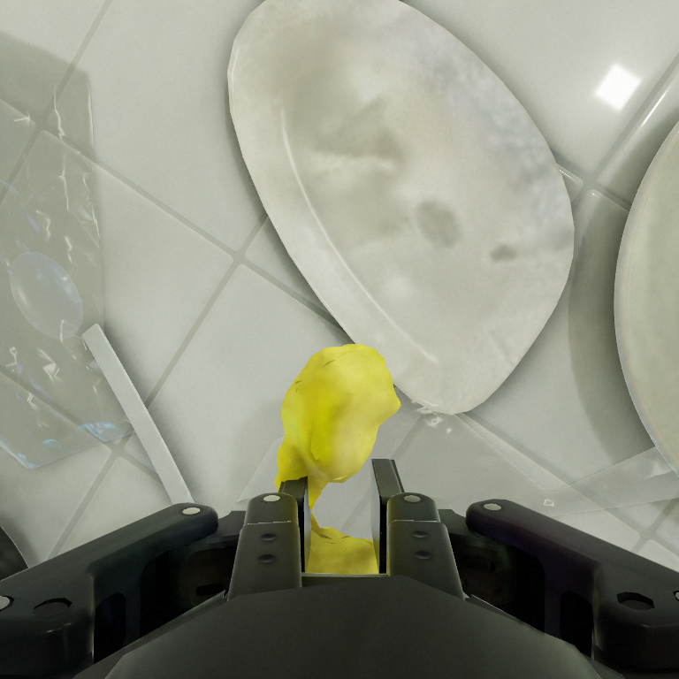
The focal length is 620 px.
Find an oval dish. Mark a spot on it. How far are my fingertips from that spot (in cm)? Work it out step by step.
Where the fingertips would meet: pixel (342, 490), depth ≈ 19.7 cm
Oval dish: pixel (448, 171), depth ≈ 27.1 cm
Ahead = object depth − fingertip depth = 27.1 − 19.7 = 7.4 cm
Right of the fingertips ≈ 4.6 cm
Down from the fingertips ≈ -12.1 cm
Straight-line distance = √(ahead² + right² + down²) = √(7.4² + 4.6² + (-12.1)²) = 14.9 cm
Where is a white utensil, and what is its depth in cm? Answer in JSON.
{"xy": [97, 350], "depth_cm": 28.8}
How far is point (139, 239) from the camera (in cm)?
29.2
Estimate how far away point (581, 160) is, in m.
0.267
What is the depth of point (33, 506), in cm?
31.2
